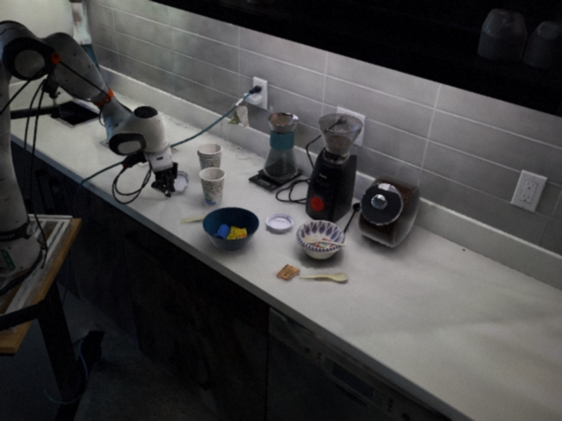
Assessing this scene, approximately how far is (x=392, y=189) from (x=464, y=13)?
518mm

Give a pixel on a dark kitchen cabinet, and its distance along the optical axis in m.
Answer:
(234, 399), 1.866 m

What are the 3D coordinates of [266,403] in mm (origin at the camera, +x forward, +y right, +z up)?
(1745, -49, -654)

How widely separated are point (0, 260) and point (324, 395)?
3.369 feet

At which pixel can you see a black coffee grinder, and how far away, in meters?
[327,167], 1.640 meters

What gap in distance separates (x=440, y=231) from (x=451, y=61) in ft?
2.31

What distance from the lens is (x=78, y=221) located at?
1.86m

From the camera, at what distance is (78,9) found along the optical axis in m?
2.37

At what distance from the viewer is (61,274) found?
2521 millimetres

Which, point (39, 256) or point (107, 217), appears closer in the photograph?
point (39, 256)

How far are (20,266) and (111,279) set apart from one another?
2.012 ft

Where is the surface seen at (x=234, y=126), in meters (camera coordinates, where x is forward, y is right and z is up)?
(2.130, -0.191, 0.347)

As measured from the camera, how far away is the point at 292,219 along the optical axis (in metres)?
1.71

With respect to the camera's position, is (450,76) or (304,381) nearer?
(450,76)

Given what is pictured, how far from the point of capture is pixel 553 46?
108.6cm

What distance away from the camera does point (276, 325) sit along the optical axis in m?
1.47

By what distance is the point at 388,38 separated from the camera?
1.26 metres

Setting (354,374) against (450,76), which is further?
(354,374)

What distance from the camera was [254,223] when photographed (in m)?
1.64

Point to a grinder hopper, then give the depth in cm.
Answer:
[349,125], 157.5 cm
